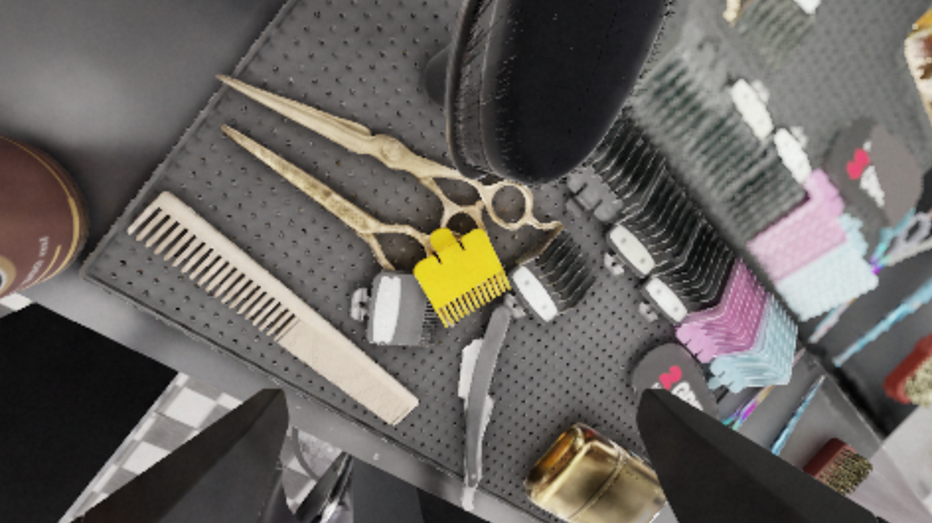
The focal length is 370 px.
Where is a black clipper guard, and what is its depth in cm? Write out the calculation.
Pixel: (670, 298)
Opposite edges: (651, 323), (724, 243)
Size in the image = √((724 - 651)² + (323 - 243)²) = 108 px
Physical size ≈ 7.5 cm
Depth = focal length · physical size / size in the image = 370 · 7.5 / 108 = 25.7 cm
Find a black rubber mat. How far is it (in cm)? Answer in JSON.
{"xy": [348, 259], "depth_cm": 20.9}
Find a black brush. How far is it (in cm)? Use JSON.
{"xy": [524, 52], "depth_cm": 7.8}
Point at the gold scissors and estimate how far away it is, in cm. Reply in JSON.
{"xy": [281, 166], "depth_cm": 18.3}
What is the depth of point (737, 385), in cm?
30.0
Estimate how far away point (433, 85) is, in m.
0.180
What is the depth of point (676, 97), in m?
0.188
